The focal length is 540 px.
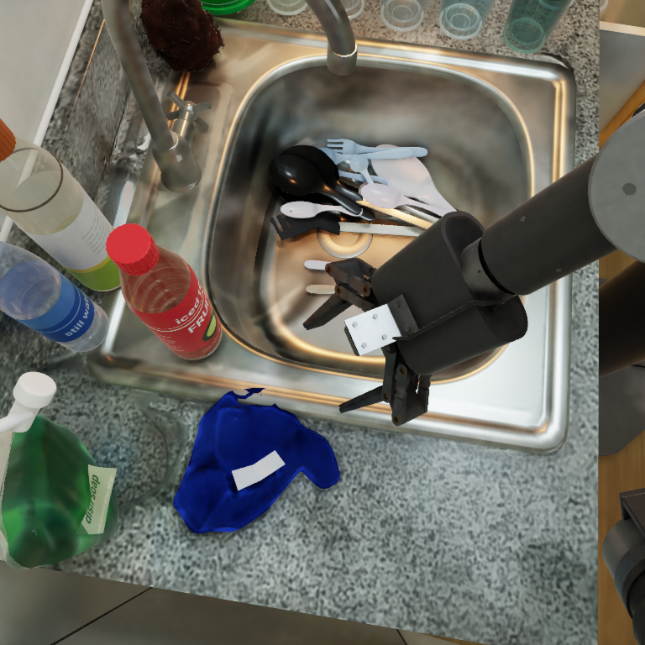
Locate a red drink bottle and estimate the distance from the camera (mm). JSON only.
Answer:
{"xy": [163, 293], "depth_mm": 422}

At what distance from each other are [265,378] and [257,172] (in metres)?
0.34

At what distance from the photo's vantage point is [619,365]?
45.89 inches

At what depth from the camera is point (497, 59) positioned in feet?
2.34

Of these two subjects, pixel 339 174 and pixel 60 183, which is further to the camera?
pixel 339 174

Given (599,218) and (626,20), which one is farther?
(626,20)

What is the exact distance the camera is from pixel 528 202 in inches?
11.73

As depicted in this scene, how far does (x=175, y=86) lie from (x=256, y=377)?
0.40m

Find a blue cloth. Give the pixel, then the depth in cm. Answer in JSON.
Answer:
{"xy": [247, 470], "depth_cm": 53.7}

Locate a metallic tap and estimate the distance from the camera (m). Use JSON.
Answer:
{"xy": [175, 157], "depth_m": 0.604}

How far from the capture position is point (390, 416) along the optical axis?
57.4 centimetres

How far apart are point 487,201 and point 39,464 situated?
0.65m

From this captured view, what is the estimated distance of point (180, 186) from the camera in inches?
25.57

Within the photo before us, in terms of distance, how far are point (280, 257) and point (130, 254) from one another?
44.1 centimetres

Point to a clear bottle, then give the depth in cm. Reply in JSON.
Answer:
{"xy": [41, 306], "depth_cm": 46.7}

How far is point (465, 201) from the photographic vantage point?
32.38 inches

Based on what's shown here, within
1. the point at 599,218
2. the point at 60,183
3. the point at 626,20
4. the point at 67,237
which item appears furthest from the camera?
the point at 626,20

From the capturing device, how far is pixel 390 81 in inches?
29.18

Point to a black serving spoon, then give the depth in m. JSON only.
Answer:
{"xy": [291, 170], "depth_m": 0.819}

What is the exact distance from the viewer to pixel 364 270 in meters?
0.45

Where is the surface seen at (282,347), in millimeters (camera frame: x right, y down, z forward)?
(-56, 35, 758)

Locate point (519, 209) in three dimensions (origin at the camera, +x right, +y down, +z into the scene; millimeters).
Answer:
(110, -63, 302)
